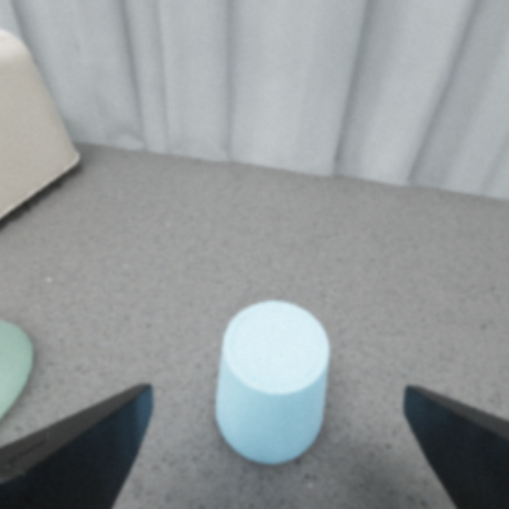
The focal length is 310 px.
Point (372, 173), left of the hand or right of it?
right
the 3d offset from hand to point (436, 104) in hand frame
Use m. Round it. Use signs: + is right and down and forward.
+0.22, -0.22, +0.30
Forward gap along the tool axis between gripper tips and the blue cup seen at (263, 352) in m? Round it.
0.05
